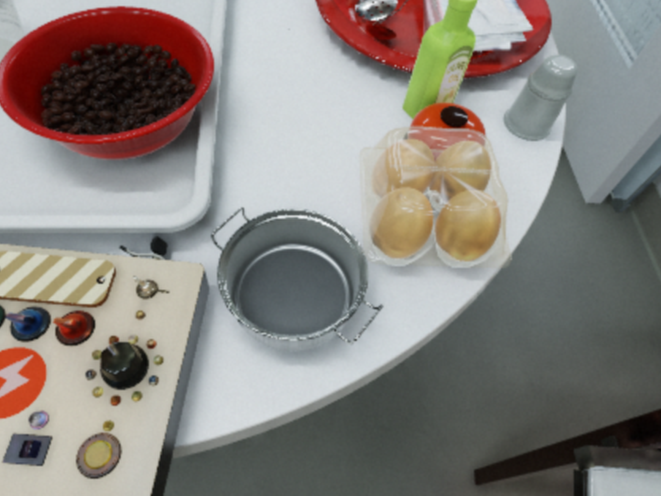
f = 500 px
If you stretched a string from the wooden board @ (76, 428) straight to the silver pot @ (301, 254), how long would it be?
They're about 184 millimetres apart.
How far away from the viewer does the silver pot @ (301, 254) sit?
I'd estimate 379 millimetres.
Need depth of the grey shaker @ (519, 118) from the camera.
Estimated at 455 millimetres.
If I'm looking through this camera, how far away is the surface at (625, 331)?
I'd estimate 1195 millimetres.
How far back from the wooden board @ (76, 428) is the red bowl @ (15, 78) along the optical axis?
Close to 108 millimetres.
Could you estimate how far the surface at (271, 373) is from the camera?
It's about 330 millimetres away.
